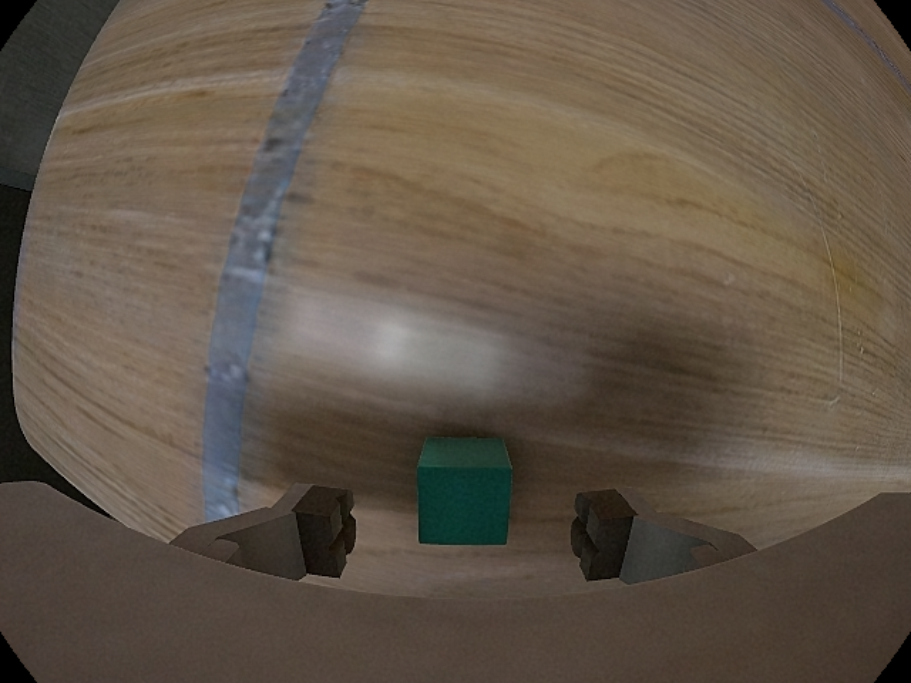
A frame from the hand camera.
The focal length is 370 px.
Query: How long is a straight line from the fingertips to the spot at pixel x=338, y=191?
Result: about 0.106m
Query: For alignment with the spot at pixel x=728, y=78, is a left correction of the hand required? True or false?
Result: false
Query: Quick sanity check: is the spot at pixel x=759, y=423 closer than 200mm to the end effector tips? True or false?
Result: true
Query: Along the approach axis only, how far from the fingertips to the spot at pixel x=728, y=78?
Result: about 0.028m
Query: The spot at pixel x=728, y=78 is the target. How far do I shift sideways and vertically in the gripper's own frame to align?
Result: right 0.118m, up 0.160m
